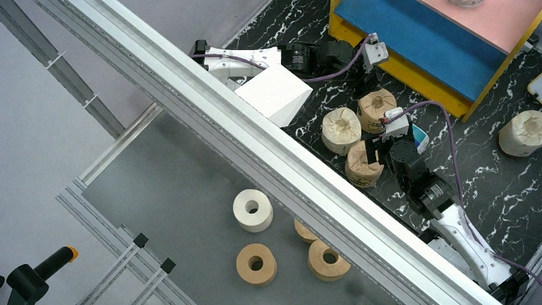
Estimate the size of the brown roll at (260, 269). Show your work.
Physical size ≈ 11.7 cm
Endpoints: (241, 249), (271, 280)
Size in pixels = √((271 - 241)² + (280 - 249)²) = 43 px
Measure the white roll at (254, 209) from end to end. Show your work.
Physical size ≈ 10.0 cm
Endpoints: (236, 218), (269, 202)
Size in pixels = √((269 - 236)² + (218 - 202)²) = 37 px
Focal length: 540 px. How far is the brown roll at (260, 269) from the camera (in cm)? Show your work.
Depth = focal length · physical size / size in pixels = 540 · 11.7 / 43 = 146.9 cm
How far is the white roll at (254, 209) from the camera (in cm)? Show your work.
Depth = focal length · physical size / size in pixels = 540 · 10.0 / 37 = 145.9 cm
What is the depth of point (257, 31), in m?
1.757
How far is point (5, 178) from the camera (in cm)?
245.9
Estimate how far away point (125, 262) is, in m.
1.539
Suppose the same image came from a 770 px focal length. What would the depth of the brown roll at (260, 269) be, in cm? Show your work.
Depth = focal length · physical size / size in pixels = 770 · 11.7 / 43 = 209.5 cm
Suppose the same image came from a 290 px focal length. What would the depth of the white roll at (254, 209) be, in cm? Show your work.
Depth = focal length · physical size / size in pixels = 290 · 10.0 / 37 = 78.4 cm
